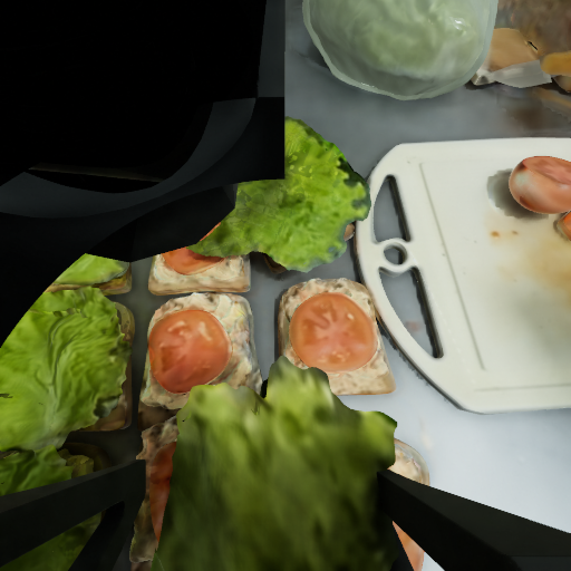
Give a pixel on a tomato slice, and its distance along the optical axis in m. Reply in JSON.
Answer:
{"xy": [345, 346], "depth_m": 0.216}

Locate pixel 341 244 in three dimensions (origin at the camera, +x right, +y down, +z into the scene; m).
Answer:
(0.045, -0.033, 0.235)

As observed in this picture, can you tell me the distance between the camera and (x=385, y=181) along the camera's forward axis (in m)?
0.314

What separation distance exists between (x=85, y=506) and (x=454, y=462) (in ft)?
0.763

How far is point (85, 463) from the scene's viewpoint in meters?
0.195

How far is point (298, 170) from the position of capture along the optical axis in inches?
9.99

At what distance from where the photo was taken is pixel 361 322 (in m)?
0.225

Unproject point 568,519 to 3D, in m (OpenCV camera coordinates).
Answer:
(0.194, 0.160, 0.200)

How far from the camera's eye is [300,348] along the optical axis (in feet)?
0.705

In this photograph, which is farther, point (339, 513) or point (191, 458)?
point (191, 458)

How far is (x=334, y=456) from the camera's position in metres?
0.091

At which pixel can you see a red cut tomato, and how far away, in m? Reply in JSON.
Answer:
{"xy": [545, 175], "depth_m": 0.255}

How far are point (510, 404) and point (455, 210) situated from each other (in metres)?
0.178

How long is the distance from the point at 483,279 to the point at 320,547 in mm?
256

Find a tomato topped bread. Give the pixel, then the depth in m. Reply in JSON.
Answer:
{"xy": [165, 283], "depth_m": 0.253}

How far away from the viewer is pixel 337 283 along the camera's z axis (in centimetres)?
24.8

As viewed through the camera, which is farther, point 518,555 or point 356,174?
point 356,174

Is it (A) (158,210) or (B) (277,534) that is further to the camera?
(B) (277,534)

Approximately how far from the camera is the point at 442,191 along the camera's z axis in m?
0.297

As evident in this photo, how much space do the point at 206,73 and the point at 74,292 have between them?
0.826 ft
